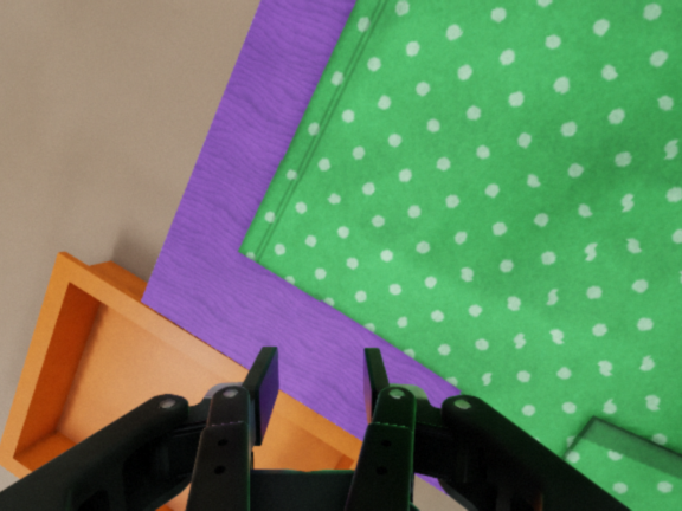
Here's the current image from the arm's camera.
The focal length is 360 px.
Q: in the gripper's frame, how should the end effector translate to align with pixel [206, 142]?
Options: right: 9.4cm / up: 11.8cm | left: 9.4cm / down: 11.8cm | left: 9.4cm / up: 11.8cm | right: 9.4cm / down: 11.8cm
left: 9.4cm / up: 11.8cm
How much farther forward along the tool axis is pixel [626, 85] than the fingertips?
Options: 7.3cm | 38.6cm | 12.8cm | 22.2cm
7.3cm
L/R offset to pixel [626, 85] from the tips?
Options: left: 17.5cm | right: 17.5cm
right: 17.5cm
